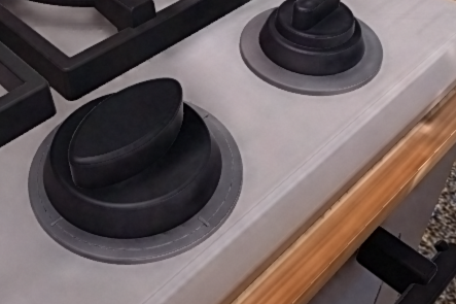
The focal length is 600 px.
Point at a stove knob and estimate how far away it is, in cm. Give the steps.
Pixel: (108, 148)
Endpoints: (51, 204), (207, 126)
Apparent size = √((207 - 51)² + (204 - 126)²) = 174 px
Real size ≈ 4.6 cm
Depth = focal length × real size / apparent size = 600 × 4.6 / 174 = 15.9 cm
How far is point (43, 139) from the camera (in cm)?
17.7
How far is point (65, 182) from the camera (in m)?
0.150
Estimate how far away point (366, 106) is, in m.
0.186
